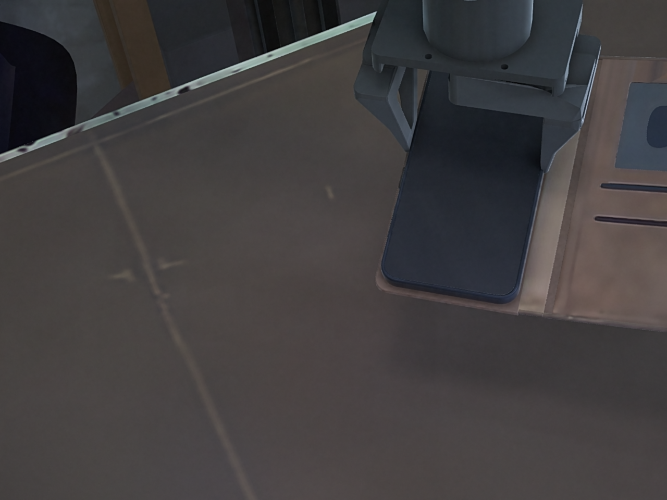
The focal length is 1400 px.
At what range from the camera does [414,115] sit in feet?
2.685

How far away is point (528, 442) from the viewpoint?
85.8 cm

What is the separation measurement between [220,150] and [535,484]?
35.4 centimetres

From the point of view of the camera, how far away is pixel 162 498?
0.860 metres

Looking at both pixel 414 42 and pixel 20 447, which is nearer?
pixel 414 42

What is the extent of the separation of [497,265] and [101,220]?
34.2 centimetres

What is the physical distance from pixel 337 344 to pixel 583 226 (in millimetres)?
202

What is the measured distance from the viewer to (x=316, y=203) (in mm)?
992

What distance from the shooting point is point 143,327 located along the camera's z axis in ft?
3.090

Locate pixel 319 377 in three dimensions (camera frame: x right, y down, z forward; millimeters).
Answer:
(-9, 82, 903)

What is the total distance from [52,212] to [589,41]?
43.1 cm

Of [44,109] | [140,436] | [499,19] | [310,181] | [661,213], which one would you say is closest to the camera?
[499,19]

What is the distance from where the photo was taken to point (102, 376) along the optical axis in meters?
0.921

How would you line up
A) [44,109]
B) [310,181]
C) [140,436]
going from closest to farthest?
1. [140,436]
2. [310,181]
3. [44,109]

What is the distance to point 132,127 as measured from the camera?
1.058 metres

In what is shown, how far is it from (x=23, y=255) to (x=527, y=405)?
371mm

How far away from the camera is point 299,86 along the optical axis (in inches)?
41.95

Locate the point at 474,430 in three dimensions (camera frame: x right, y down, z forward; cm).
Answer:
(8.7, 11.2, 86.7)

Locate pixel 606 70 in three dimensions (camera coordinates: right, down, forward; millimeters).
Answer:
(161, -106, 830)

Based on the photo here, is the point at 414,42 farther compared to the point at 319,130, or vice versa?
the point at 319,130

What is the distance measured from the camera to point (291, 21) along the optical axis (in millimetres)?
1493

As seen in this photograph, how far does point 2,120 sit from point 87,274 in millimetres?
884

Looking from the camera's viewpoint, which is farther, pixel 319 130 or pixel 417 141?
pixel 319 130
